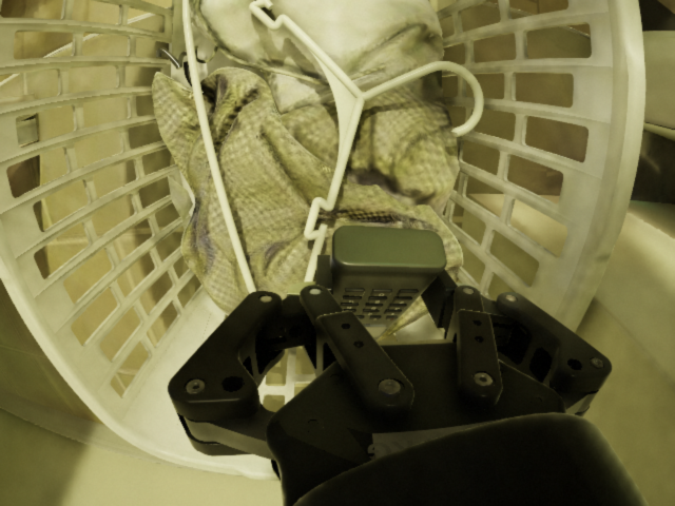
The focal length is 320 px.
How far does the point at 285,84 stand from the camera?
0.27 metres

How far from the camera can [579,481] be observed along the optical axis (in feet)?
0.08

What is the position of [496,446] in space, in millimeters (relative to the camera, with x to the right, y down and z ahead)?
(21, 26, 33)

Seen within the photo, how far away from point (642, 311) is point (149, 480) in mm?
930

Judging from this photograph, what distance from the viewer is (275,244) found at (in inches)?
12.34

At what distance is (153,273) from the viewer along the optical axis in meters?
0.30

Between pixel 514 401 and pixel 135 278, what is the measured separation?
20.24 inches

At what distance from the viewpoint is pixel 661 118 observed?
0.711 feet

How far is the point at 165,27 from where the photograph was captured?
25.8 cm

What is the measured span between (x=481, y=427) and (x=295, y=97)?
30.1cm

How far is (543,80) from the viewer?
0.32 metres

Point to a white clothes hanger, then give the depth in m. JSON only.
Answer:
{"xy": [343, 93], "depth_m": 0.235}

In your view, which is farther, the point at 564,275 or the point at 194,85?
the point at 194,85

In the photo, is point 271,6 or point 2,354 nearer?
point 271,6

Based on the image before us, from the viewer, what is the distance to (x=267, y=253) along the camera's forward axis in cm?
30.8

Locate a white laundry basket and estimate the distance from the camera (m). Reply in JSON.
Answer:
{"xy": [89, 366], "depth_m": 0.201}

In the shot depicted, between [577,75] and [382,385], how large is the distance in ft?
0.67

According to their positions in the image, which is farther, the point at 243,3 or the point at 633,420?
the point at 243,3

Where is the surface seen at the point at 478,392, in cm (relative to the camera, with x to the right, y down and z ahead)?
(3.4, 3.4, 6.7)
